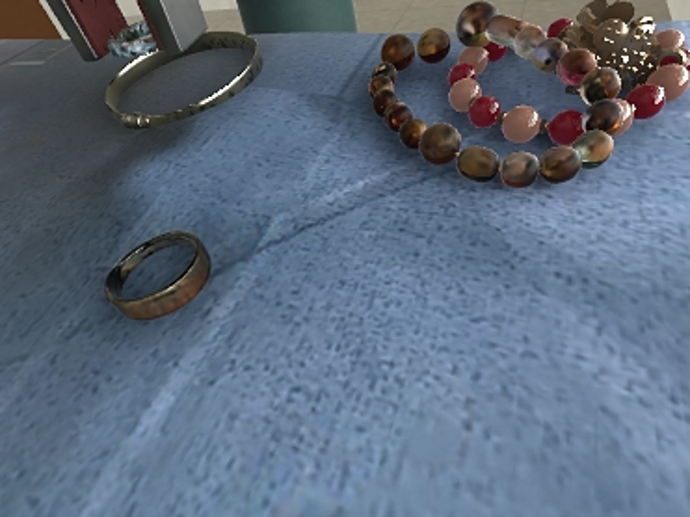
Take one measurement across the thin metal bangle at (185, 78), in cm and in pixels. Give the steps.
Real size ≈ 5.5 cm
Endpoints: (108, 107), (260, 51)
Apparent size = √((260 - 108)² + (107 - 51)²) = 162 px
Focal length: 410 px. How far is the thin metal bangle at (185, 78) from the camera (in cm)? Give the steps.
Depth = focal length · real size / apparent size = 410 · 5.5 / 162 = 13.9 cm
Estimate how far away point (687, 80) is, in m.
0.093
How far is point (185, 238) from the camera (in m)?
0.091
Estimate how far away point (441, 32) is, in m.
0.121
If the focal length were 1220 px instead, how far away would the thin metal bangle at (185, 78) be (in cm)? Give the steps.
Depth = focal length · real size / apparent size = 1220 · 5.5 / 162 = 41.4 cm
